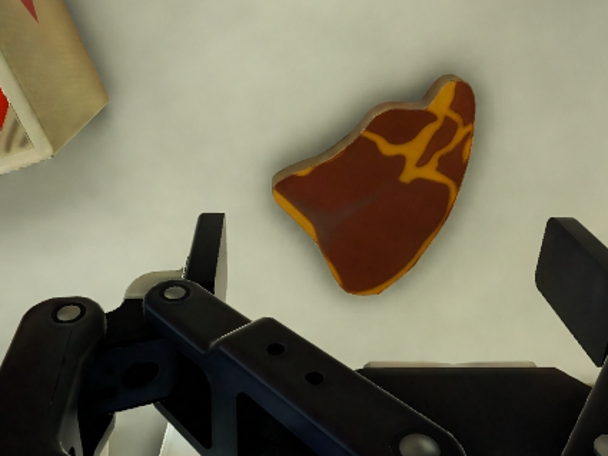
Q1. How much more remote from the camera is the brown toy food slice @ (385, 195) than the spot at pixel (427, 390)? Measure in m.
A1. The brown toy food slice @ (385, 195) sits 0.132 m further back.

Q2. How much more remote from the camera is the spot at pixel (322, 298) than the spot at pixel (399, 160)? Measure in m.
A2. The spot at pixel (322, 298) sits 0.037 m further back.

Q3. How much more remote from the camera is the spot at pixel (348, 268) than the spot at pixel (108, 363)? Measure in m.
A3. The spot at pixel (348, 268) sits 0.133 m further back.

Q4. Quick one: depth of the spot at pixel (534, 289)? Measure in m.
A4. Somewhere near 0.264 m.

Q5. Work out how far the spot at pixel (146, 225) is from the camera's viewpoint. Measure in m.
A5. It's roughly 0.241 m from the lens.

Q6. how far the brown toy food slice @ (385, 195) from the spot at pixel (399, 160)
Measure in m.
A6. Roughly 0.014 m.

Q7. Next, the distance between the spot at pixel (427, 390) and the spot at pixel (534, 289). Measure in m.
A7. They're about 0.187 m apart.

